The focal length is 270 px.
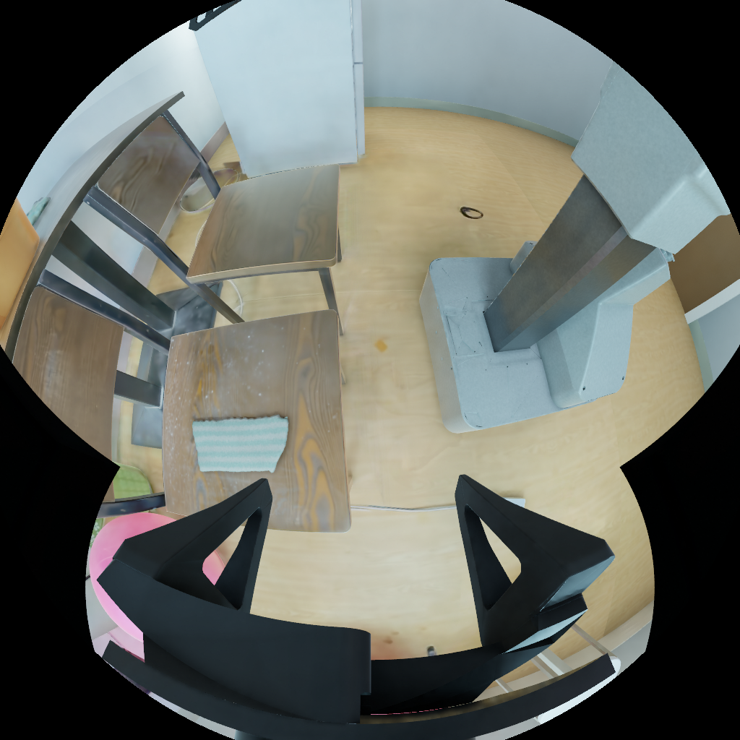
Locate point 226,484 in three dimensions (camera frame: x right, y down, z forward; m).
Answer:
(-0.250, 0.200, 0.399)

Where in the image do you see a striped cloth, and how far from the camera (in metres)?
[253, 454], 0.408 metres

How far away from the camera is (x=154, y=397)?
755mm

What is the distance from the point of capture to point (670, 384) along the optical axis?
864mm

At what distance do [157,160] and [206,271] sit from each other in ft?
1.048

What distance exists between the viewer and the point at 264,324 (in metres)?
0.478

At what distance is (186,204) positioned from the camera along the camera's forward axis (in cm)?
111.8

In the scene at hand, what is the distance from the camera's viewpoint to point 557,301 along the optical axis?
394 mm

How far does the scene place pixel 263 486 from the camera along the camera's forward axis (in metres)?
0.108

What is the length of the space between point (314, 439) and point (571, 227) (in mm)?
538

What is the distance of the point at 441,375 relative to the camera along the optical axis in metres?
0.754

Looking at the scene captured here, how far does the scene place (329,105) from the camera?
0.825m

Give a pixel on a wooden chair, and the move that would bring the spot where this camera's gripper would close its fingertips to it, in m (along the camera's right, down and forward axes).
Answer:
(261,228), offset (-0.253, -0.391, 0.434)

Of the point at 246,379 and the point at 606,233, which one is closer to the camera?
the point at 606,233

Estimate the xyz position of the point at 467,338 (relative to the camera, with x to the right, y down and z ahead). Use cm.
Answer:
(25.4, -8.1, 66.9)

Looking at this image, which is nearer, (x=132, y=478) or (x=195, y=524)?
(x=195, y=524)

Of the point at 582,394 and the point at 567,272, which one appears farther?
the point at 582,394

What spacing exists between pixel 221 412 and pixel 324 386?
7.76 inches

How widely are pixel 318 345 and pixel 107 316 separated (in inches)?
15.42
